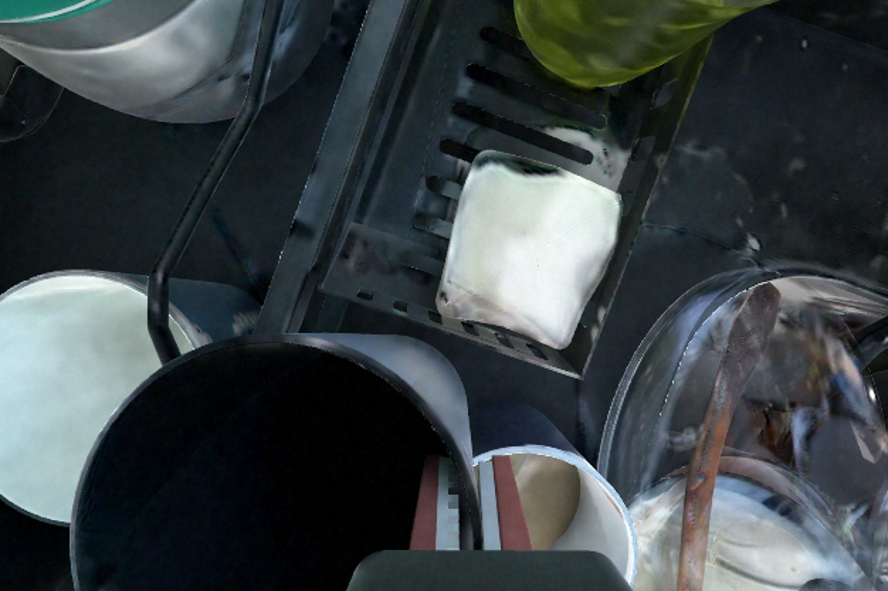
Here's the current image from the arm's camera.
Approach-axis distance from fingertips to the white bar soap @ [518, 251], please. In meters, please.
Around 0.091 meters to go.
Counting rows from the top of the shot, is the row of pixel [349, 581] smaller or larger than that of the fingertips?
The row number is larger for pixel [349, 581].
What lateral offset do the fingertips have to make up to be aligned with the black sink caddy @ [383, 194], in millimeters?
28 millimeters to the left to line up with the black sink caddy @ [383, 194].
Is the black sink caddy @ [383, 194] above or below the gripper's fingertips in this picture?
The black sink caddy @ [383, 194] appears above the gripper's fingertips in the picture.
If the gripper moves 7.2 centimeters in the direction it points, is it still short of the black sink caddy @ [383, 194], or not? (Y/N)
Y
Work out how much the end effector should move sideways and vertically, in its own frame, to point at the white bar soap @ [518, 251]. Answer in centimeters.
Aligning the claw with the white bar soap @ [518, 251] in the gripper's frame takes 1.9 centimeters to the right and 2.9 centimeters up.
